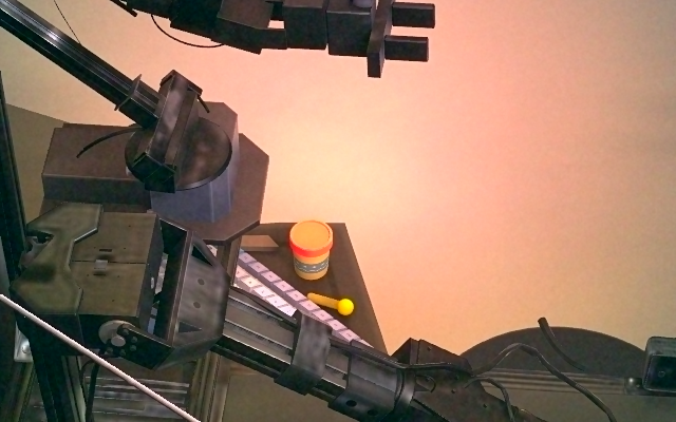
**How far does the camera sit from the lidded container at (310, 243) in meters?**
1.9 metres

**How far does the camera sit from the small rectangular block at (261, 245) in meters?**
1.9 metres

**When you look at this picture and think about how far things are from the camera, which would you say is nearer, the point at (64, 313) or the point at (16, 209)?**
The point at (64, 313)

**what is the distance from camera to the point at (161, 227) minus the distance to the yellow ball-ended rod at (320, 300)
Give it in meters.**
-0.7 metres

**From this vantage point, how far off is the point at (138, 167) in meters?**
1.7 metres

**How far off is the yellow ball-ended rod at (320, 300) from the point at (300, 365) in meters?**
0.7 metres

